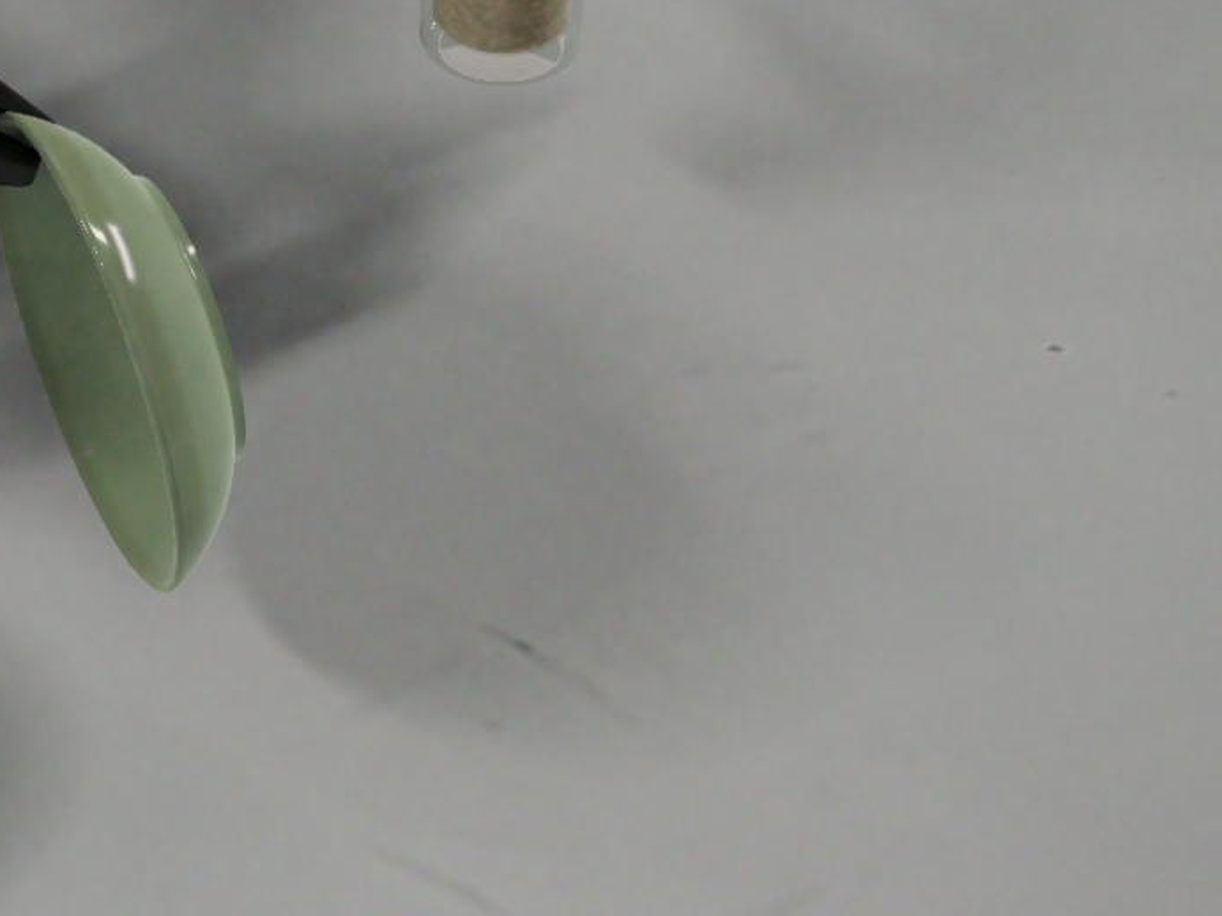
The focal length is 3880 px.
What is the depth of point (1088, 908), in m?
0.77
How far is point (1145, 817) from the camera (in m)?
0.79
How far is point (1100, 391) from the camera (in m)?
0.90
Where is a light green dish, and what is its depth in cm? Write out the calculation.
Position in the image: (87, 324)
Opposite edges: (56, 124), (201, 558)
Size in pixels = √((201 − 56)² + (558 − 124)²) = 458 px
Actual size ≈ 8.8 cm
Distance from the camera = focal length × actual size / size in pixels = 3880 × 8.8 / 458 = 74.6 cm
